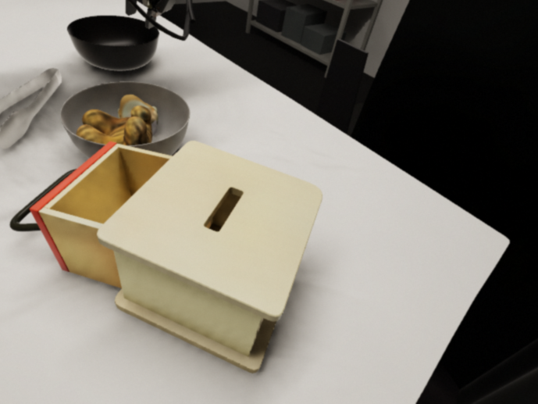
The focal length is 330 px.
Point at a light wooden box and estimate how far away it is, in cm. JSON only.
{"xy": [194, 208], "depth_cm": 29.2}
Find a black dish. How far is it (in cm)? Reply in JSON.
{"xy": [119, 41], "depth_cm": 75.1}
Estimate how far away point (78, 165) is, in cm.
46.7
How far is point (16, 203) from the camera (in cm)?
40.3
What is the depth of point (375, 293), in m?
0.387
